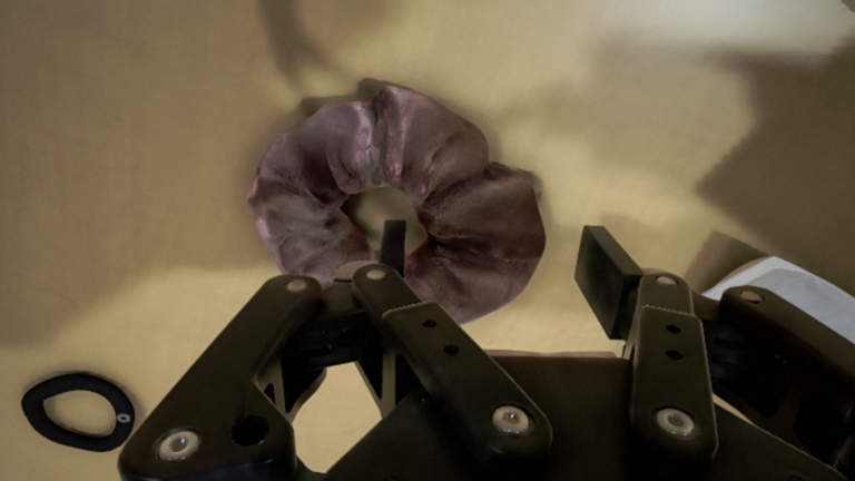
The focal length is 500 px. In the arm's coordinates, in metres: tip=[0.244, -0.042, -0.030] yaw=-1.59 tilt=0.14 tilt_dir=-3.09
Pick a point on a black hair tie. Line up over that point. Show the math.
Black hair tie: pixel (31, 410)
Spot straight below the gripper: (487, 236)
Offset right in the picture ≈ -0.204 m
Offset up in the picture ≈ -0.109 m
Picture right, in the arm's axes = (cos(yaw), sin(yaw)) = (cos(-1.59), sin(-1.59)) = (-0.019, -1.000)
Picture up, in the arm's axes = (-sin(yaw), cos(yaw)) = (1.000, -0.019)
Move = offset right · picture right + offset up · picture up = -0.204 · (-0.019, -1.000) + (-0.109) · (1.000, -0.019) = (-0.105, 0.206) m
Goal = tip + move = (0.244, -0.042) + (-0.105, 0.206) = (0.139, 0.164) m
Distance to move = √((-0.105)² + 0.206²) = 0.231 m
Lined up to begin with (within 0.02 m)? 0.231 ≥ 0.02, so no
